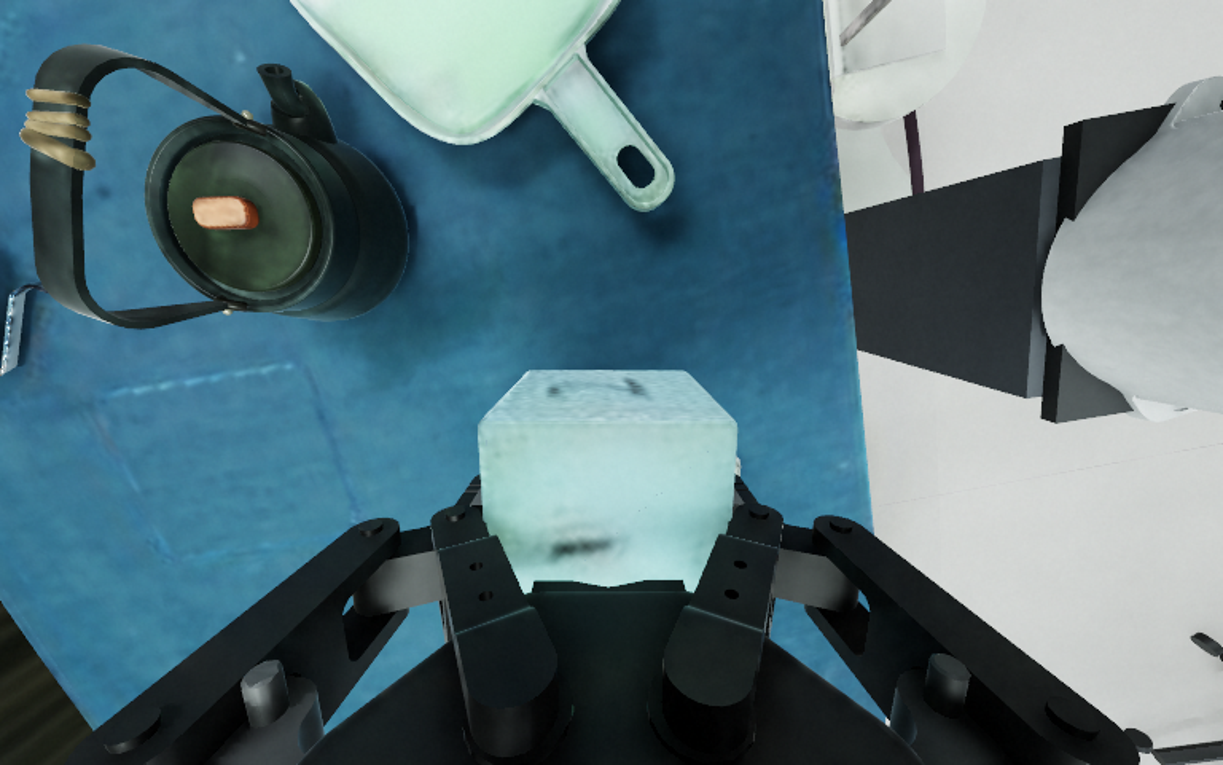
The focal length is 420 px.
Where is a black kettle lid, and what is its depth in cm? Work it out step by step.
Pixel: (269, 235)
Edges: (205, 274), (282, 159)
Span in the image = √((282 - 205)² + (274 - 159)²) = 138 px
Real span ≈ 6.1 cm
Distance from the camera = focal length × real span / span in the image = 420 × 6.1 / 138 = 18.6 cm
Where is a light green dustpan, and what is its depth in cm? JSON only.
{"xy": [443, 66], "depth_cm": 21.6}
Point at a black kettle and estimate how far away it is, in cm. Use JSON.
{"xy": [333, 179], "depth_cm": 18.3}
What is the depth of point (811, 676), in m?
0.07
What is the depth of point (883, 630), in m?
0.08
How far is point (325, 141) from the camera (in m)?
0.20
